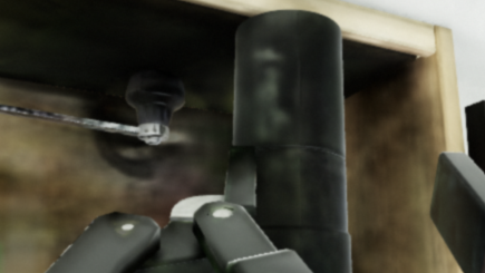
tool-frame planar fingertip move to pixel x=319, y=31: Left: 0 centimetres and up: 4 centimetres
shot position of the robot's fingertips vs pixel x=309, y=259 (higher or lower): Higher
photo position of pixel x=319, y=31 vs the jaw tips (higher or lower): Higher
